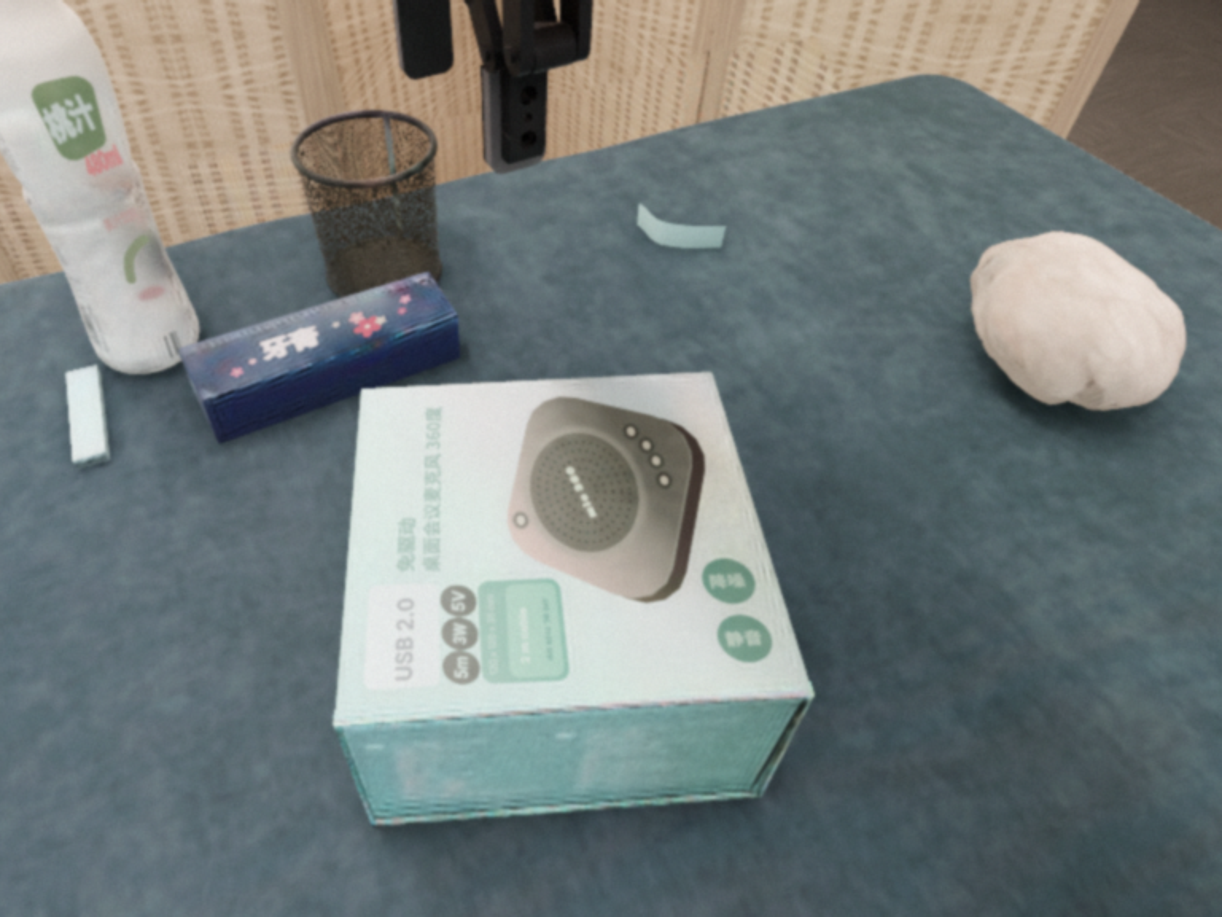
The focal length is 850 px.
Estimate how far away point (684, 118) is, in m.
1.184
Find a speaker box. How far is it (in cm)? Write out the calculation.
Location: (634, 642)
Edge pixels: (343, 609), (776, 577)
Size in the image = sqrt((776 - 343)^2 + (609 - 577)^2) = 434 px
Real size ≈ 16.0 cm
Depth = focal length * real size / size in the image = 850 * 16.0 / 434 = 31.3 cm
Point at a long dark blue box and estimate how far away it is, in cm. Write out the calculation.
Location: (290, 349)
Edge pixels: (197, 396), (454, 310)
Size in the image = sqrt((454 - 197)^2 + (396 - 310)^2) = 271 px
Real size ≈ 15.8 cm
Depth = focal length * real size / size in the image = 850 * 15.8 / 271 = 49.6 cm
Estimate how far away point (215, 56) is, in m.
1.039
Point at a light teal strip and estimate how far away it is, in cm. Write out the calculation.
Location: (700, 241)
Edge pixels: (638, 221), (722, 243)
Size in the image = sqrt((722 - 638)^2 + (243 - 221)^2) = 87 px
Real size ≈ 6.5 cm
Depth = focal length * real size / size in the image = 850 * 6.5 / 87 = 63.5 cm
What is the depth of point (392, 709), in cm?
28.2
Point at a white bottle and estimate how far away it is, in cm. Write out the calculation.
Location: (107, 220)
Edge pixels: (26, 202), (130, 150)
Size in the image = sqrt((130 - 26)^2 + (202 - 150)^2) = 116 px
Real size ≈ 6.0 cm
Depth = focal length * real size / size in the image = 850 * 6.0 / 116 = 44.0 cm
